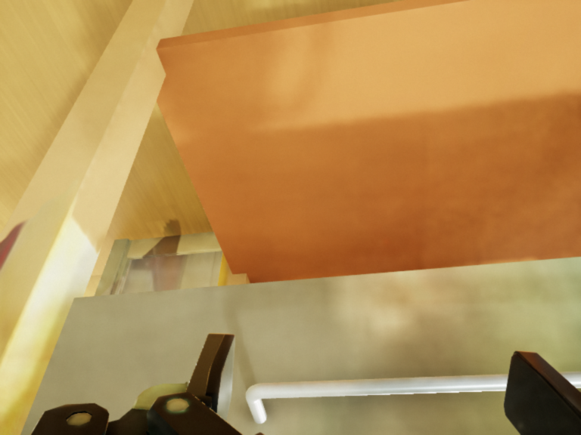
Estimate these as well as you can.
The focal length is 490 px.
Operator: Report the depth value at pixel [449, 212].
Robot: 35.5 inches.
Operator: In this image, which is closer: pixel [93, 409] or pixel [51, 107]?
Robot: Pixel [93, 409] sits closer.
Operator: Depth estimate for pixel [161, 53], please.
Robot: The depth is 26.9 inches.
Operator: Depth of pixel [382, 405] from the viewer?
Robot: It's 11.1 inches away.
